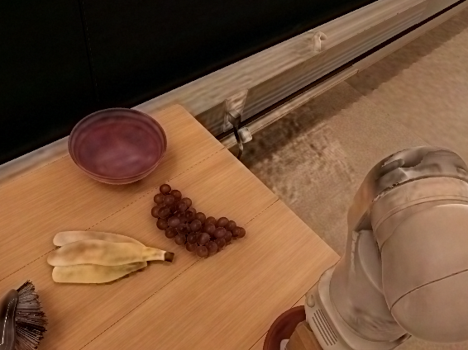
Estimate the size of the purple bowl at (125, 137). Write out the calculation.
Actual span ≈ 15.5 cm
Edges: (68, 146), (167, 146)
Span in pixels = 167 - 68 = 99 px
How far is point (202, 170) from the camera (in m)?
0.760
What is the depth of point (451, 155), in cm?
29.0
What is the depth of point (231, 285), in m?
0.632
